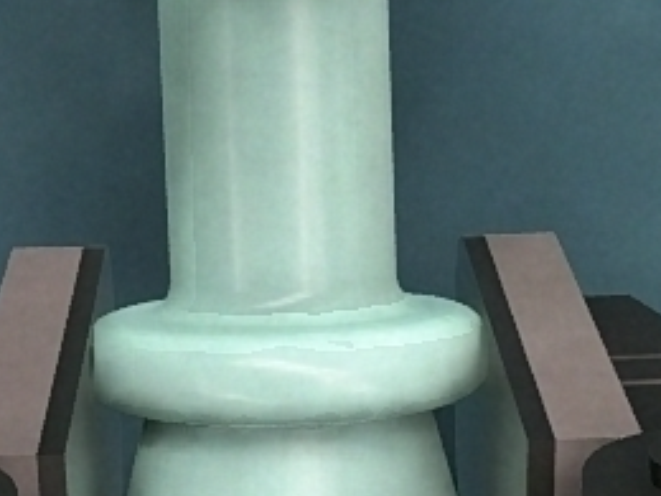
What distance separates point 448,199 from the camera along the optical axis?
191 mm

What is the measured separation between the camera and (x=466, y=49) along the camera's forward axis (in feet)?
0.631

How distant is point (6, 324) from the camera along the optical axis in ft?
0.462

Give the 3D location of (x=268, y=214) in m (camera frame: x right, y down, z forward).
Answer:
(-0.004, -0.002, 0.137)

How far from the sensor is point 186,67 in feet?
0.452

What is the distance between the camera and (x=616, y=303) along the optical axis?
153 mm

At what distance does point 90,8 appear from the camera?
19.3cm

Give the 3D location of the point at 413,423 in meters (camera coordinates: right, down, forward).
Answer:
(0.005, 0.011, 0.141)

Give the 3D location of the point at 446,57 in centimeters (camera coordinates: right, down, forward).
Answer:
(1.0, -1.7, 19.2)

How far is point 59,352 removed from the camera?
0.136 meters

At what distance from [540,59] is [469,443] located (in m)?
0.049

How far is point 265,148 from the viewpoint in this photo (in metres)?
0.136

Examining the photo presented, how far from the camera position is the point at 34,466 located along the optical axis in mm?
123
